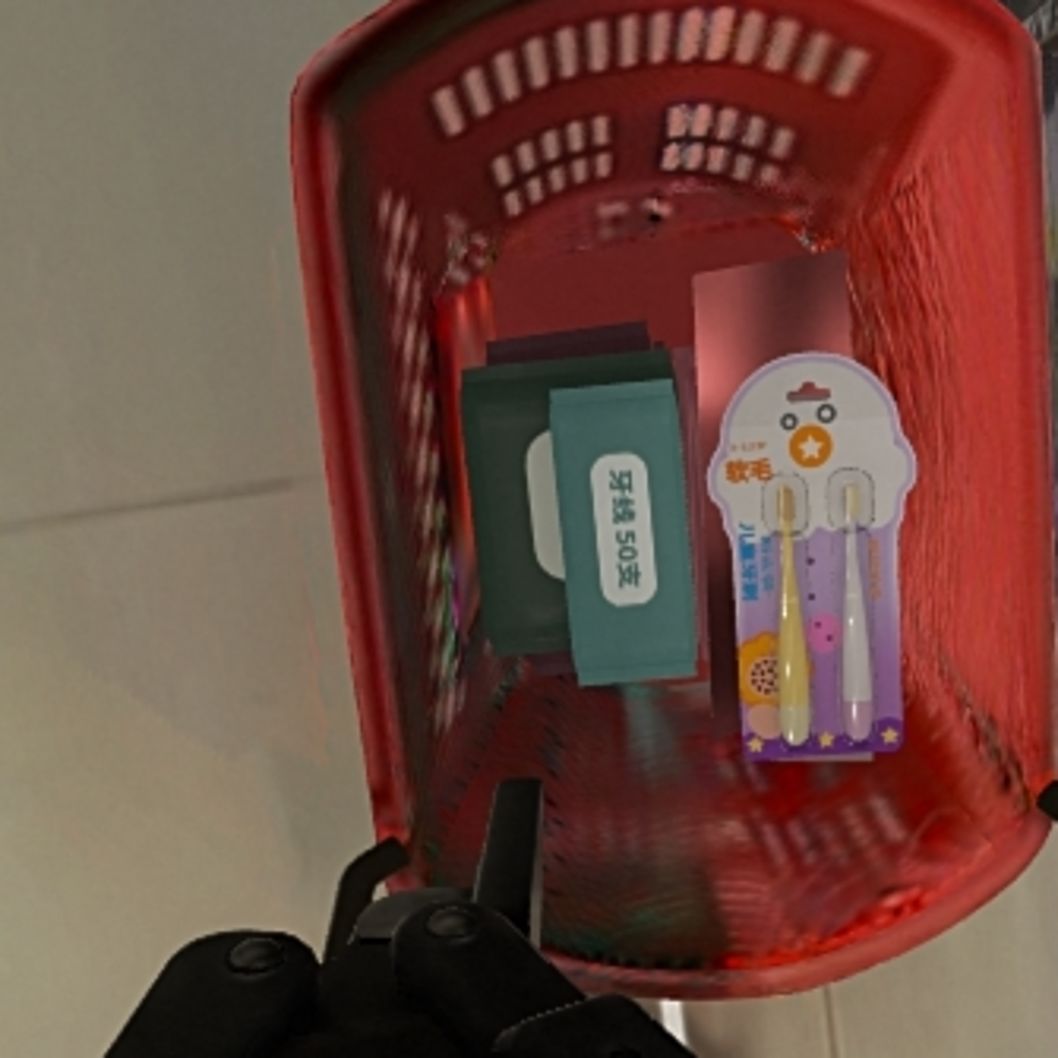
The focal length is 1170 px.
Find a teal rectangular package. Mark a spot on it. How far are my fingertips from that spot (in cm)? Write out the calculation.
Where the fingertips would meet: at (799, 820), depth: about 16.9 cm
Teal rectangular package: at (633, 443), depth: about 64.6 cm
Forward = object depth - fingertip depth = 64.6 - 16.9 = 47.7 cm
Right of the fingertips: about -0.8 cm
Down from the fingertips: about -11.1 cm
Distance = sqrt(forward^2 + right^2 + down^2) = sqrt(47.7^2 + (-0.8)^2 + (-11.1)^2) = 49.0 cm
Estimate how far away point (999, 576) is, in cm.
54.2
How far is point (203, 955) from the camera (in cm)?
10.9
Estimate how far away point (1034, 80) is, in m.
0.486
